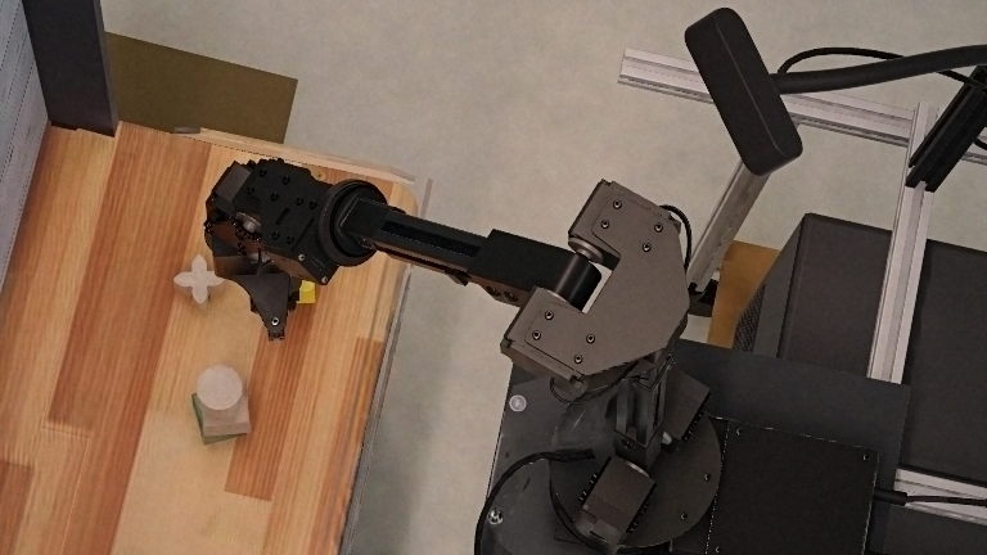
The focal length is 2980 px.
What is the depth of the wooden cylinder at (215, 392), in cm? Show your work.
Actual span ≈ 2.8 cm
Edges: (196, 392), (242, 392)
Apparent span = 242 − 196 = 46 px
Depth = focal length × actual span / apparent span = 2980 × 2.8 / 46 = 181.4 cm
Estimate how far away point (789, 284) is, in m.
2.014
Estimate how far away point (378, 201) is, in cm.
164.0
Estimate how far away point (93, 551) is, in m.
1.860
